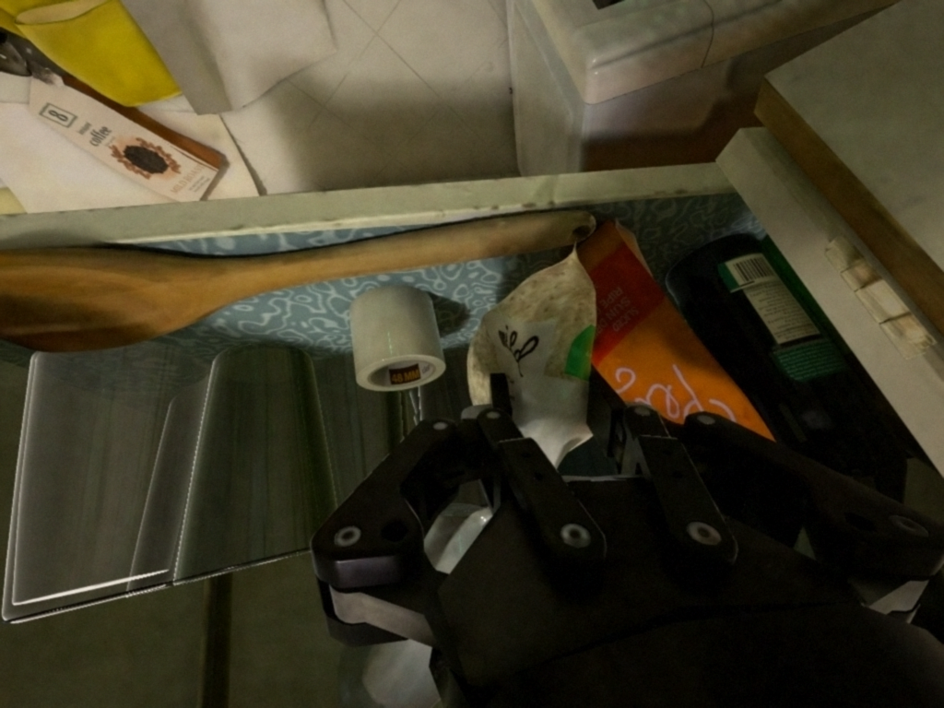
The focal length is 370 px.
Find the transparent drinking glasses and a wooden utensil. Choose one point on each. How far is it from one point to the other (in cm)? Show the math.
Transparent drinking glasses: pixel (253, 438), depth ~ 21.4 cm
Wooden utensil: pixel (130, 289), depth ~ 17.1 cm
Difference across the image ~ 8.6 cm
Depth difference = 21.4 - 17.1 = 4.3 cm
Straight-line distance = sqrt(difference across the image**2 + depth difference**2) = sqrt(8.6**2 + 4.3**2) = 9.6 cm
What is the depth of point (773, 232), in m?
0.197
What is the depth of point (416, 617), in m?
0.072
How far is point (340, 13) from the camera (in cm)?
38.4
